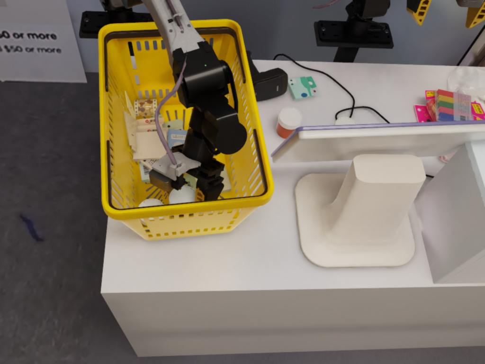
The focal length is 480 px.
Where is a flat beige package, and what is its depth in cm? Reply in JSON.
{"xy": [131, 136], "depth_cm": 100.6}
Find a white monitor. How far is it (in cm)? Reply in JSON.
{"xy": [376, 215], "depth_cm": 91.6}
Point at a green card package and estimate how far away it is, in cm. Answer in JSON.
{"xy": [298, 87], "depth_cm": 120.5}
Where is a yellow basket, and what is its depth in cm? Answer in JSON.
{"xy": [161, 74], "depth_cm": 106.6}
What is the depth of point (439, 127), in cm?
77.6
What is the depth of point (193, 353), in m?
1.564
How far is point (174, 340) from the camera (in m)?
1.360
